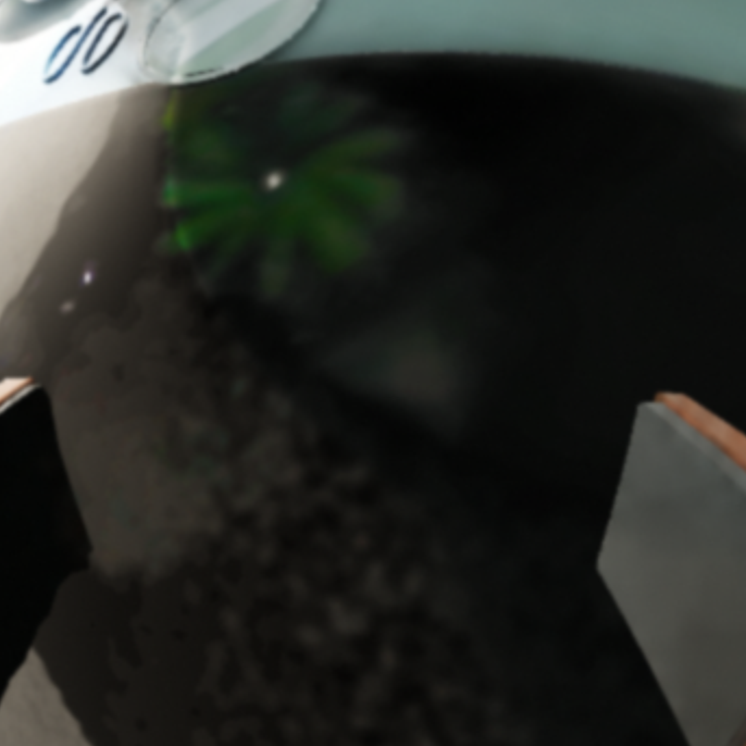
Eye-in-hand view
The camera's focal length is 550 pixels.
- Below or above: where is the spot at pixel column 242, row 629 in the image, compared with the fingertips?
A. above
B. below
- B
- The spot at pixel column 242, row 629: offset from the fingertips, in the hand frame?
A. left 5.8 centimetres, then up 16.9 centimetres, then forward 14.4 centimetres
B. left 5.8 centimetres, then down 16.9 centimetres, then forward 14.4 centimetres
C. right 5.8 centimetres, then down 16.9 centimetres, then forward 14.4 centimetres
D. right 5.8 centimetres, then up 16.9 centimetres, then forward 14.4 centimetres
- B
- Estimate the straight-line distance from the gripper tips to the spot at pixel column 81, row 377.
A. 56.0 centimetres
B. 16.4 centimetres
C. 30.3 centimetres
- C
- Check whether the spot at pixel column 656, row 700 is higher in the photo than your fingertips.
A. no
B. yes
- A
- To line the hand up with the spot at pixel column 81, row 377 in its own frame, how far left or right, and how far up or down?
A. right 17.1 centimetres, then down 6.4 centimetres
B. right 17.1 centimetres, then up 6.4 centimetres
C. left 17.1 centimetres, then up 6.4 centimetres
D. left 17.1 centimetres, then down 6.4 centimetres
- D
